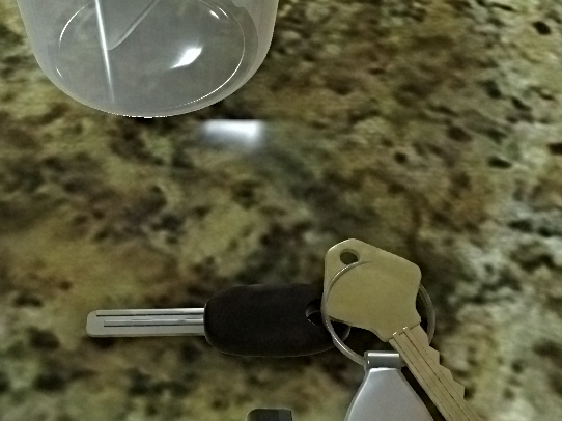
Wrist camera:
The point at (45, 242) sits 9.6 inches from the camera.
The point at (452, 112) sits 11.0 inches from the camera.
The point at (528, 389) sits 8.8 inches from the camera.
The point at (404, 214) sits 10.1 inches from the camera.
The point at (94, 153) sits 10.4 inches from the camera.
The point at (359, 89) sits 11.2 inches from the camera.
